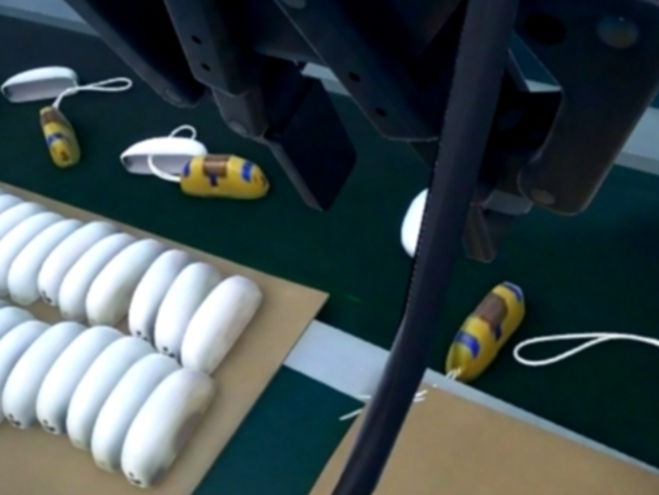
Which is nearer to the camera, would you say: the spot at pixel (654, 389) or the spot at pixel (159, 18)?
The spot at pixel (159, 18) is nearer.
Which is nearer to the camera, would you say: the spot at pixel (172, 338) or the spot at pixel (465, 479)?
The spot at pixel (465, 479) is nearer.
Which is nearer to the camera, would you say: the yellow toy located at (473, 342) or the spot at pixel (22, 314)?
The yellow toy located at (473, 342) is nearer.
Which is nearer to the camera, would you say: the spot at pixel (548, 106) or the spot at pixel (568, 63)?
The spot at pixel (568, 63) is nearer.
